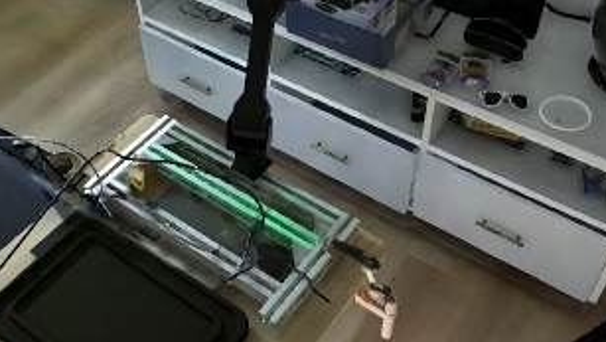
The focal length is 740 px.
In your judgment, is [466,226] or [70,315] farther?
[466,226]

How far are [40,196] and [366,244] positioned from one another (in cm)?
68.7

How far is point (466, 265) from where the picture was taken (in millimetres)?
2252

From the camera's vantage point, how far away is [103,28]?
119.93 inches

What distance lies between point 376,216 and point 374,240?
36.39 inches

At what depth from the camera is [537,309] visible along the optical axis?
2155 millimetres

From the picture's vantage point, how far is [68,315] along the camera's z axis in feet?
4.35

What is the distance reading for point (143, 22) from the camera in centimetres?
248.6

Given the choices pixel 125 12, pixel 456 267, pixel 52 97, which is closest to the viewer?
pixel 456 267

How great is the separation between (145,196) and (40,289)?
28.9cm

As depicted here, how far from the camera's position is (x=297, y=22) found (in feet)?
6.61

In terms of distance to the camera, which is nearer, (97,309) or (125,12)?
(97,309)

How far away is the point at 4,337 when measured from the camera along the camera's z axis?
128.6cm

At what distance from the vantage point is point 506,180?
1.97m

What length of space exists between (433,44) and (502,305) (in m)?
0.77

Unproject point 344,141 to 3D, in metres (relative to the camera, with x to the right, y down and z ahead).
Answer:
(0.120, -0.088, 2.197)

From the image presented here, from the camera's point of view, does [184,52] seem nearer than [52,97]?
Yes

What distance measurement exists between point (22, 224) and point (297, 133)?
1029 millimetres

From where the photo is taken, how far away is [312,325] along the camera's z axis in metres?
1.33

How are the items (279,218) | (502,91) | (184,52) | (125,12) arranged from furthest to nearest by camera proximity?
(125,12) → (184,52) → (502,91) → (279,218)

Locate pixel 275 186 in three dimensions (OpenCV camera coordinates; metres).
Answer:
(-0.057, 0.032, 1.494)

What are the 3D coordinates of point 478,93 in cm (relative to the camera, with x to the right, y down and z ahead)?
(43.5, -19.3, 188.5)

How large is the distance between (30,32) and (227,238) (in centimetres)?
201.2
